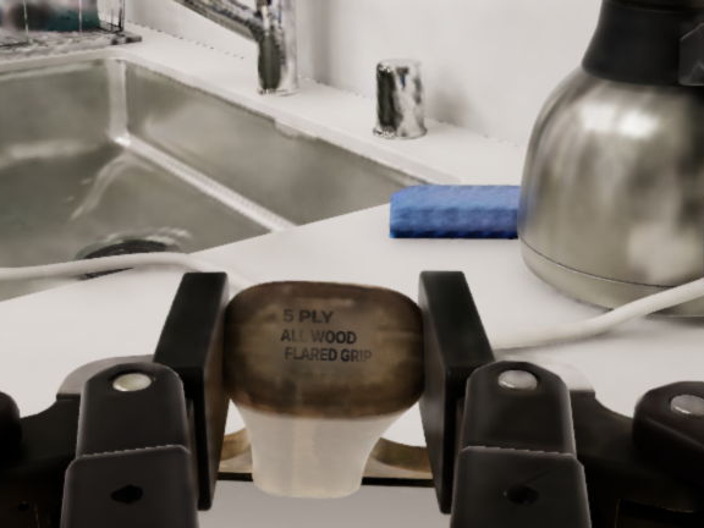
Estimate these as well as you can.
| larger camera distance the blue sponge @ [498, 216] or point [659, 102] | the blue sponge @ [498, 216] |
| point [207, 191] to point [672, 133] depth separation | 66 cm |
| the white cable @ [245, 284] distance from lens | 59 cm |
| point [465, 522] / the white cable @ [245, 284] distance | 52 cm |
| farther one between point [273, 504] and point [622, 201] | point [622, 201] |
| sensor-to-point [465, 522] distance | 8 cm |
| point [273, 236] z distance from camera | 69 cm |
